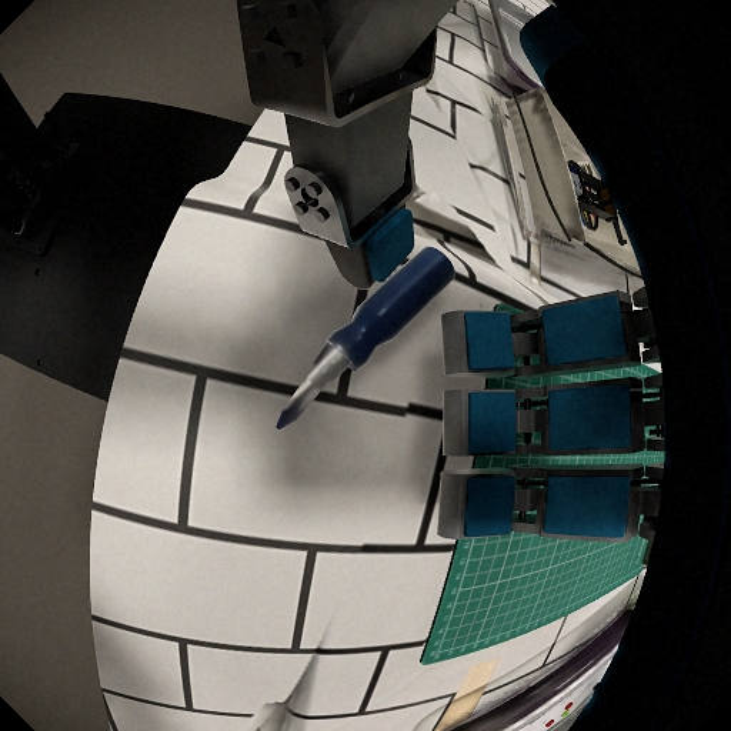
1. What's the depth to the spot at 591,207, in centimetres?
about 23.7 centimetres
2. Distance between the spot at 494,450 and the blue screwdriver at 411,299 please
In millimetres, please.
about 65 millimetres
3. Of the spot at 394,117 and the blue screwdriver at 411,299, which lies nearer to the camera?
the spot at 394,117
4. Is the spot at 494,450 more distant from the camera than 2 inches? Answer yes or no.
yes
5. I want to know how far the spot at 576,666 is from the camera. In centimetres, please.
about 19.0 centimetres
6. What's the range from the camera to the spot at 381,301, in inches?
about 5.0 inches
